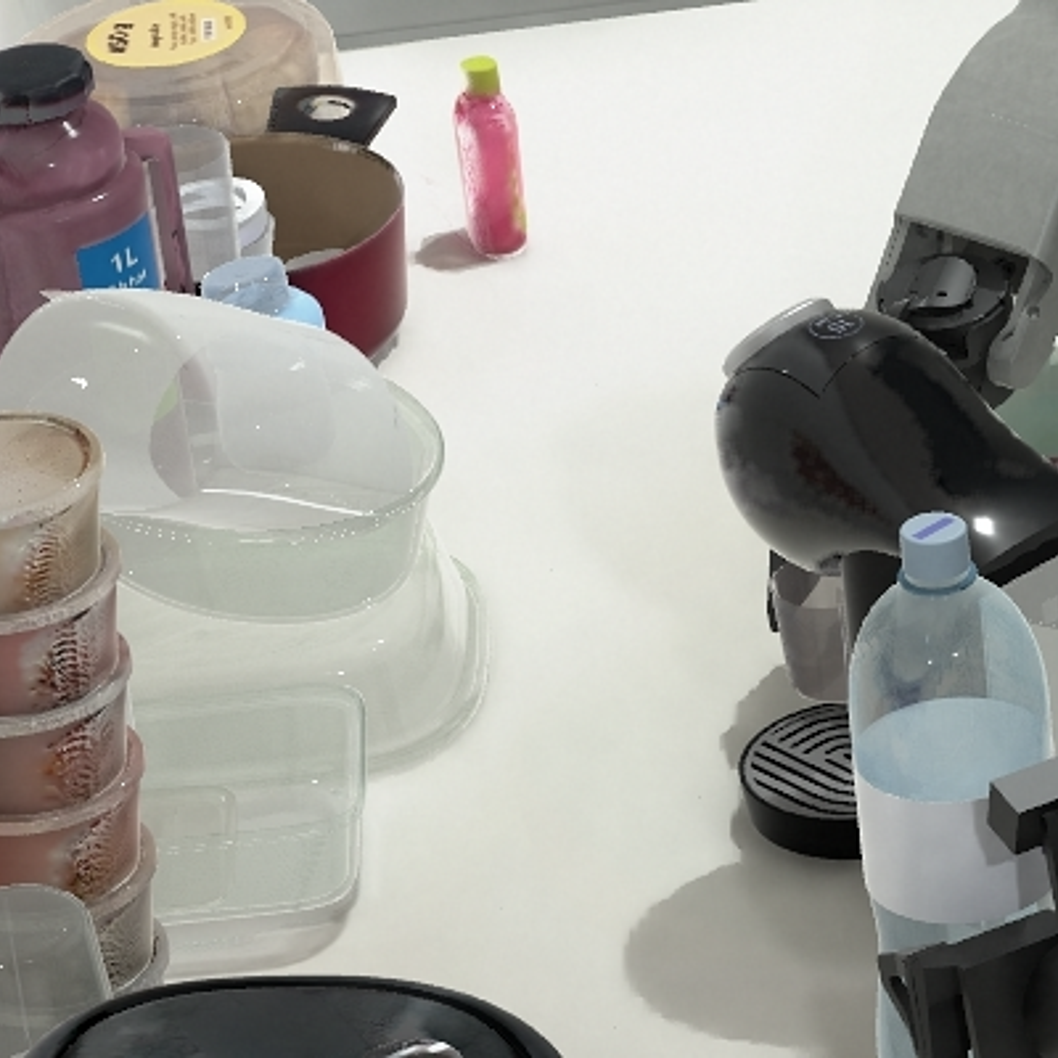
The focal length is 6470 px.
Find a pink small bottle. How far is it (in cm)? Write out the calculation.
Pixel: (503, 194)
Edges: (482, 100), (500, 256)
Size in the image = √((500 − 482)² + (256 − 100)²) = 157 px
Physical size ≈ 9.0 cm
Distance from the camera = focal length × physical size ÷ size in the image = 6470 × 9.0 ÷ 157 = 370.9 cm
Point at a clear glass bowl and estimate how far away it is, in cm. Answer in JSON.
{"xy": [263, 564], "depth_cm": 307.3}
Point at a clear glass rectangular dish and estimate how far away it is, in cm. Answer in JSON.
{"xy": [318, 768], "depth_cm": 307.9}
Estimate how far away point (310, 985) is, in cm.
239.2
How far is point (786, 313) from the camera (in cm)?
291.0
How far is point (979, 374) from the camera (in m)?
3.178
